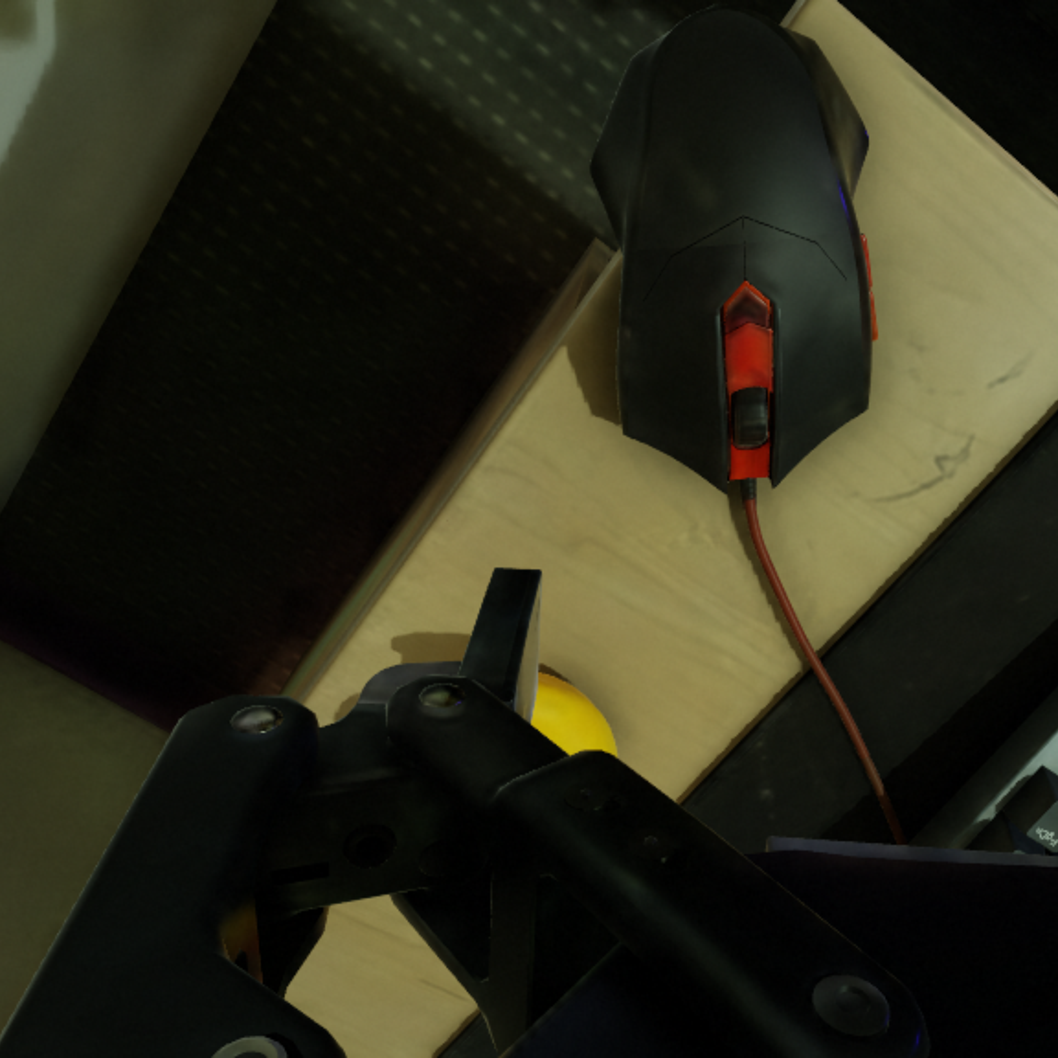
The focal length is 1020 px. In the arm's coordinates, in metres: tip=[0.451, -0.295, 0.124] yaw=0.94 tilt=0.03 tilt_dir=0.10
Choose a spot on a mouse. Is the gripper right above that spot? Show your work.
Mouse: at (708, 382)
Where the gripper would land: (744, 429)
Error right in the picture ≈ -0.010 m
Error up in the picture ≈ 0.012 m
Picture right, in the arm's axes = (cos(yaw), sin(yaw)) = (cos(0.94), sin(0.94)) = (0.590, 0.808)
Picture up, in the arm's axes = (-sin(yaw), cos(yaw)) = (-0.808, 0.590)
Move = error right · picture right + error up · picture up = -0.010 · (0.590, 0.808) + 0.012 · (-0.808, 0.590) = (-0.016, -0.001) m
Goal = tip + move = (0.451, -0.295) + (-0.016, -0.001) = (0.435, -0.296) m
Distance to move = √((-0.016)² + (-0.001)²) = 0.016 m
Lined up (within 0.02 m)? 0.016 < 0.02, so yes
